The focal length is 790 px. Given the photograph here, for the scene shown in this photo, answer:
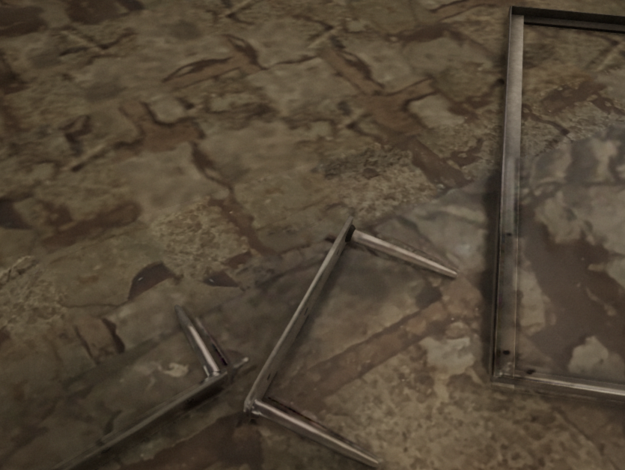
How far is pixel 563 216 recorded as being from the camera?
1188 millimetres

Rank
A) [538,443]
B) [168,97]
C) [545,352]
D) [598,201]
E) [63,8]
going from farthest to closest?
[63,8] > [168,97] > [598,201] > [545,352] > [538,443]

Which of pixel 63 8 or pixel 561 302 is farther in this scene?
pixel 63 8

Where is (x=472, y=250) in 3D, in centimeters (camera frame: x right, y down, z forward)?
(23.0, 2.2, 113.5)

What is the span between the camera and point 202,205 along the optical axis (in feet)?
3.897

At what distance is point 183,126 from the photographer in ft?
4.327

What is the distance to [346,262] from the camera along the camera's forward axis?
111.4 centimetres

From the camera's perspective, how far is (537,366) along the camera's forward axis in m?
1.000

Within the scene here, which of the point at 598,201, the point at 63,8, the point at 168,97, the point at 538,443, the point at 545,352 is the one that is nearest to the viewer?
the point at 538,443

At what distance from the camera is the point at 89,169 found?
123.8 cm

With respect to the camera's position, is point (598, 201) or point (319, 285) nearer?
point (319, 285)

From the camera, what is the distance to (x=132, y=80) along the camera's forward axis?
1.407 metres

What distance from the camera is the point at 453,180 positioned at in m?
1.240

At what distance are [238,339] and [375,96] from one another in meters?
0.571

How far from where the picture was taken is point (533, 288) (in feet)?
3.572

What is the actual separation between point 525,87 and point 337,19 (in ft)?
1.320

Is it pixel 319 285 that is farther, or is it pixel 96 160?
pixel 96 160

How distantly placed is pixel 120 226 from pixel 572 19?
0.997 metres

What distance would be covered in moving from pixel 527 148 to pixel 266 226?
46.3cm

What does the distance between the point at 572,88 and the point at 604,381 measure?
0.631 metres

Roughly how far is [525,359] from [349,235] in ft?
0.942

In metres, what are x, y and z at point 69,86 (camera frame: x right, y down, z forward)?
(-0.430, -0.262, 1.390)

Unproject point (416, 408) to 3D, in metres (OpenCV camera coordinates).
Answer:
(0.125, 0.207, 0.952)
